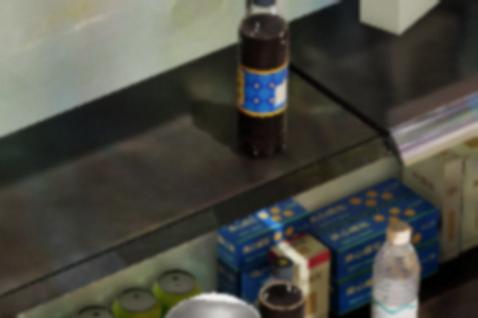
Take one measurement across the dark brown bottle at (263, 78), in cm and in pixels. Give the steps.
Real size ≈ 6.0 cm
Edge pixels: (238, 78), (286, 79)
Apparent size = √((286 − 238)² + (79 − 78)²) = 48 px
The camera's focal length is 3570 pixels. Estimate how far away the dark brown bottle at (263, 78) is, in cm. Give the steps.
Depth = focal length × real size / apparent size = 3570 × 6.0 / 48 = 446.2 cm
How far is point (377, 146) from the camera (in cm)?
455.4
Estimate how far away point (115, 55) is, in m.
4.624
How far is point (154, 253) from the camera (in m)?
4.398
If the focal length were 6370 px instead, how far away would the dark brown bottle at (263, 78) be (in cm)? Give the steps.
Depth = focal length × real size / apparent size = 6370 × 6.0 / 48 = 796.2 cm
